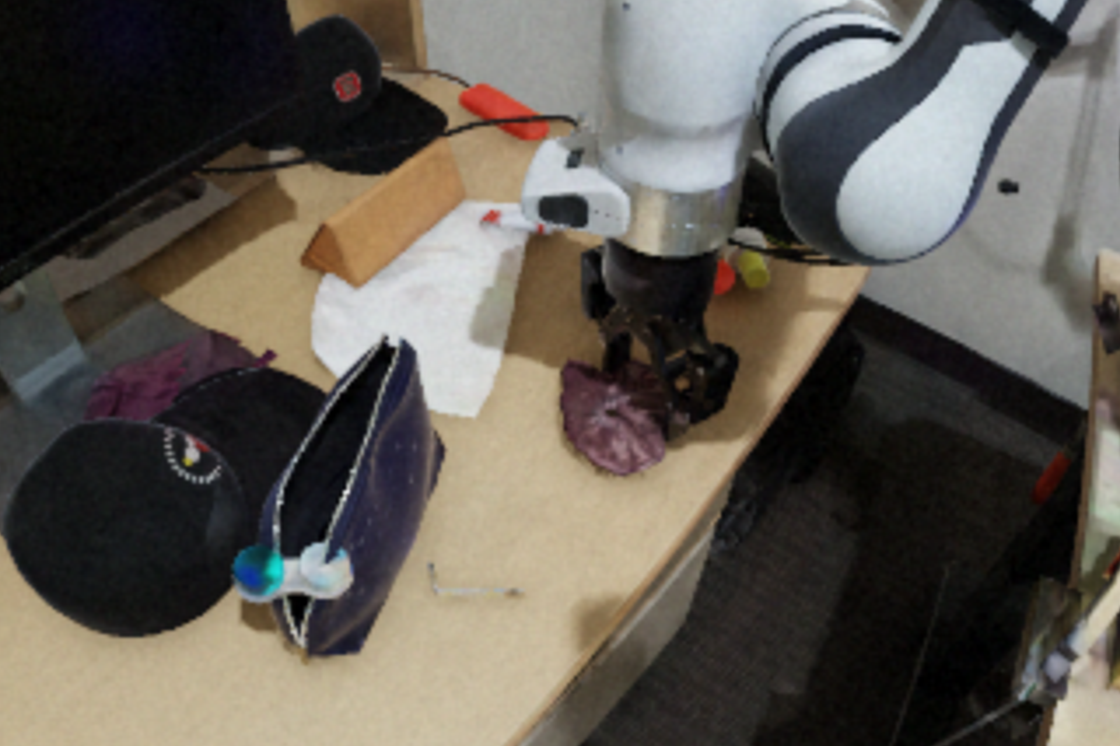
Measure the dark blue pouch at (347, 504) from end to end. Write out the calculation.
Actual size ≈ 18.6 cm
Edge pixels: (283, 633), (419, 361)
Size in pixels = √((419 − 283)² + (633 − 361)²) = 304 px
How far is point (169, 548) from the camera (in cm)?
52.6
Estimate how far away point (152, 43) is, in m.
0.556
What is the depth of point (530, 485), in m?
0.615
